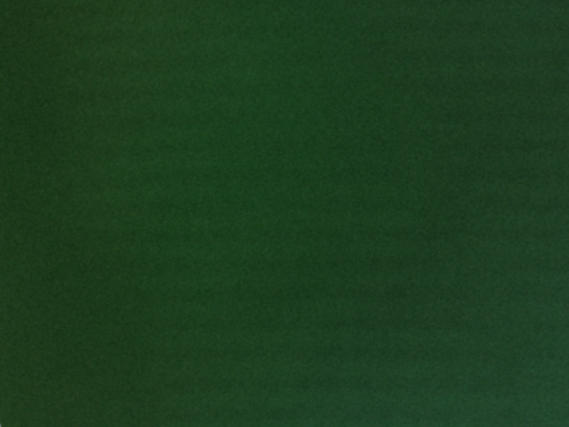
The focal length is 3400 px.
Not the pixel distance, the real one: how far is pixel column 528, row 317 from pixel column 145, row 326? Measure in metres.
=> Just about 0.043 metres.
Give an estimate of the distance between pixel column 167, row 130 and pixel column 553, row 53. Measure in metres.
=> Looks like 0.044 metres.
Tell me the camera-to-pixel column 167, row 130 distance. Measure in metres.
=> It's about 0.378 metres away.
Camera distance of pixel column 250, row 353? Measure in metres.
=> It's 0.374 metres away.
